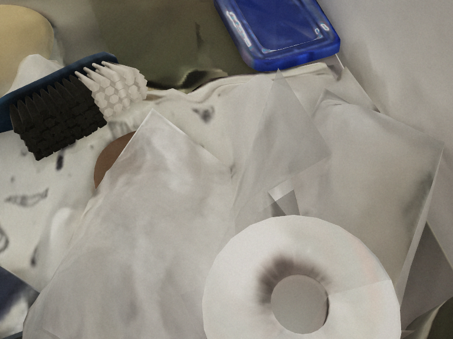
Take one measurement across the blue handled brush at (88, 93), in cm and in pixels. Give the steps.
Actual size ≈ 12.2 cm
Edge pixels: (14, 131), (137, 70)
Size in the image = √((137 - 14)² + (131 - 70)²) = 137 px
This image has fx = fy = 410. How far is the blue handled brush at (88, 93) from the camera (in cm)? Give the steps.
Depth = focal length × actual size / size in the image = 410 × 12.2 / 137 = 36.5 cm
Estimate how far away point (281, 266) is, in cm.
14.5
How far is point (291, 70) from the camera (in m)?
0.446
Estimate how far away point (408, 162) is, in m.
0.282
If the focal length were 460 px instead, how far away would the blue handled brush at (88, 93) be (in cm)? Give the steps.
Depth = focal length × actual size / size in the image = 460 × 12.2 / 137 = 41.0 cm
